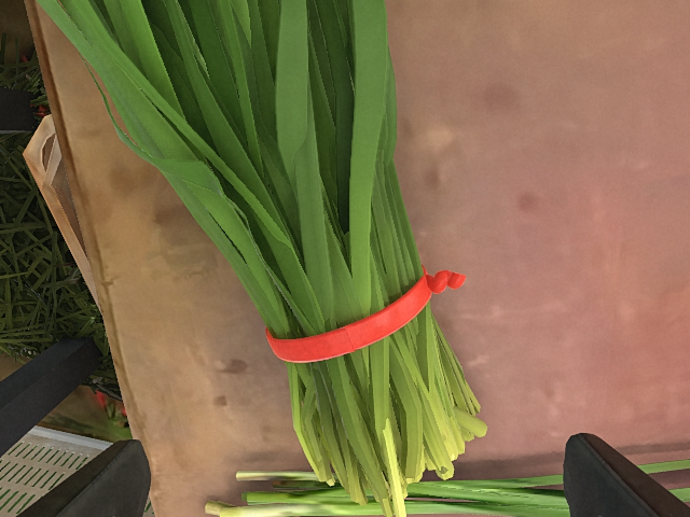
Query: Work out how far the surface at 13,305 is from the camera's viewpoint. Answer in centimetres. Leave out the unit.
Result: 54.3
Query: the depth at the surface at 14,481, in centimetres? Leave out the unit.
Result: 58.8
Query: Which is nearer to us in this shot, the surface at 649,478 or the surface at 355,27?
Result: surface at 649,478
Query: Need the farther of the surface at 482,323 and the surface at 619,473 from the camera.
Result: surface at 482,323
Query: Taking 40 centimetres as the threshold, is the surface at 684,36 beyond it from the camera?
Result: No.
Query: Measure the surface at 619,473 to the surface at 482,323, straight line. Answer in centimetres. Leave out the unit.
Result: 15.4
